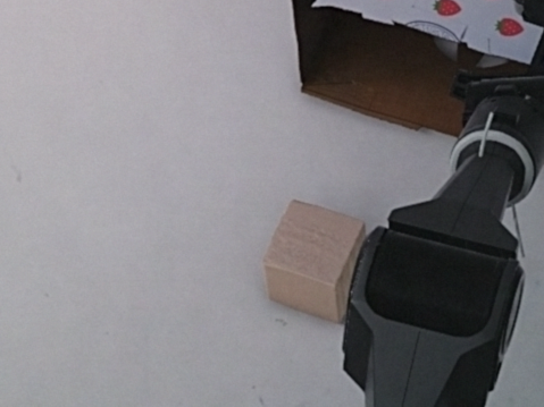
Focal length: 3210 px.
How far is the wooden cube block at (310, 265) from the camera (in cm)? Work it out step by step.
True size ≈ 8.2 cm
Opposite edges: (295, 310), (329, 209)
Size in pixels = √((329 - 295)² + (310 - 209)²) = 107 px
Depth = focal length × true size / size in pixels = 3210 × 8.2 / 107 = 246.0 cm
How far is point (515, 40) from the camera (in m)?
2.337
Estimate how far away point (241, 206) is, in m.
2.433
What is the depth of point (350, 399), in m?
2.331
